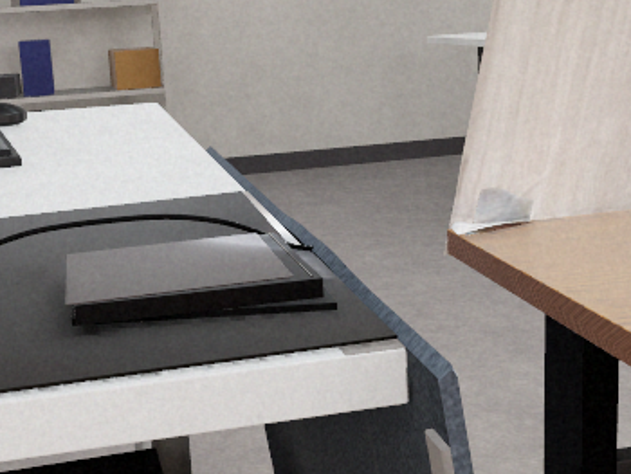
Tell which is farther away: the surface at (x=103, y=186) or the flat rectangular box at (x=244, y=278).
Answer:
the surface at (x=103, y=186)
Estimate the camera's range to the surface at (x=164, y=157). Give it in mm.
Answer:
around 1108 mm
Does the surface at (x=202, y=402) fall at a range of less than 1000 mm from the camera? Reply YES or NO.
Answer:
YES
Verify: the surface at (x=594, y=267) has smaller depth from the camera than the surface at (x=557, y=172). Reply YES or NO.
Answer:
YES
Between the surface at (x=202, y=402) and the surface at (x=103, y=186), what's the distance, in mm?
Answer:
around 533 mm
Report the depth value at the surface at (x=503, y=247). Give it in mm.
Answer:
around 687 mm
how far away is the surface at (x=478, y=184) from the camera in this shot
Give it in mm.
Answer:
around 748 mm
